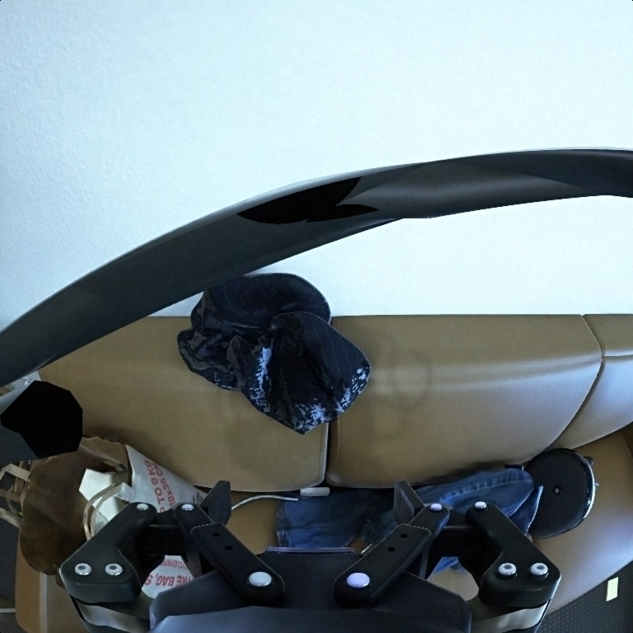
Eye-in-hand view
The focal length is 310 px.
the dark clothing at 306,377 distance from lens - 37.1cm
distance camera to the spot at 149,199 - 32.7cm
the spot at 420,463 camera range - 50.6cm
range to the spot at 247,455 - 48.4cm
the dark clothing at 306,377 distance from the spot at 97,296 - 36.1cm
